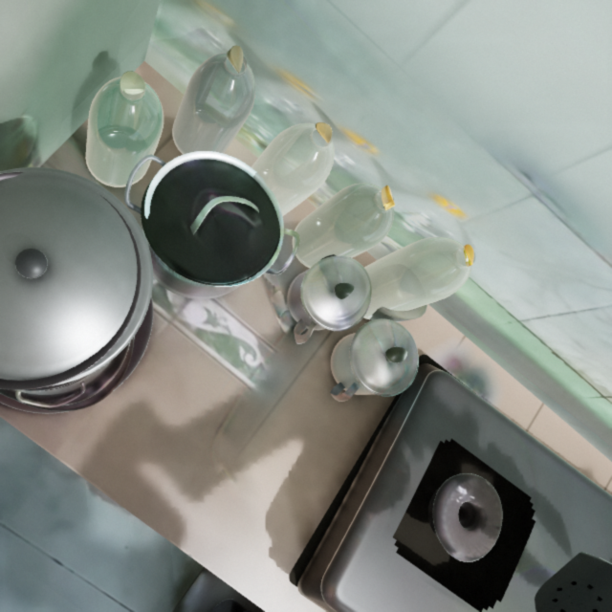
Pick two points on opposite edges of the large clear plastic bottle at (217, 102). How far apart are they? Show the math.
Physical span ≈ 9.4 cm
Endpoints: (185, 90), (249, 115)
Apparent span = √((249 − 185)² + (115 − 90)²) = 69 px
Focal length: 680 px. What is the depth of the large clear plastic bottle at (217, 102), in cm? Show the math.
Depth = focal length × physical span ÷ apparent span = 680 × 9.4 ÷ 69 = 92.6 cm
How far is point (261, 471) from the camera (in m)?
1.08
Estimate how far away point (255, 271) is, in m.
0.95
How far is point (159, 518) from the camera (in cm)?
102.0
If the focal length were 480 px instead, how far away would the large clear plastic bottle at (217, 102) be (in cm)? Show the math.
Depth = focal length × physical span ÷ apparent span = 480 × 9.4 ÷ 69 = 65.4 cm
